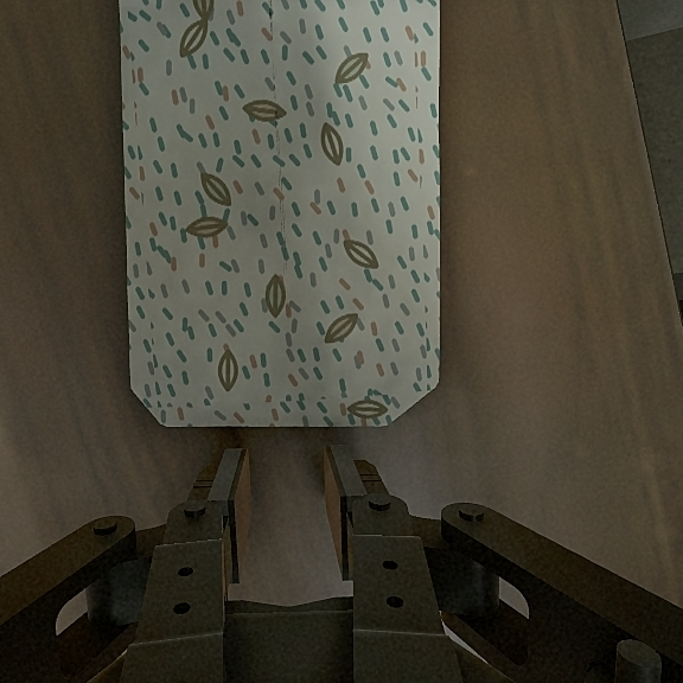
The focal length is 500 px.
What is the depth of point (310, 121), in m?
0.140
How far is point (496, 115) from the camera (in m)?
0.152
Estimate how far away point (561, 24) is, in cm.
15.0
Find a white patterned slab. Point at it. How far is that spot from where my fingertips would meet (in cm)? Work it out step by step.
Where the fingertips would meet: pixel (287, 486), depth ≈ 15.1 cm
White patterned slab: pixel (319, 235), depth ≈ 14.2 cm
Forward = object depth - fingertip depth = 14.2 - 15.1 = -0.9 cm
Right of the fingertips ≈ 0.9 cm
Down from the fingertips ≈ -7.4 cm
Total distance = sqrt(forward^2 + right^2 + down^2) = sqrt((-0.9)^2 + 0.9^2 + (-7.4)^2) = 7.5 cm
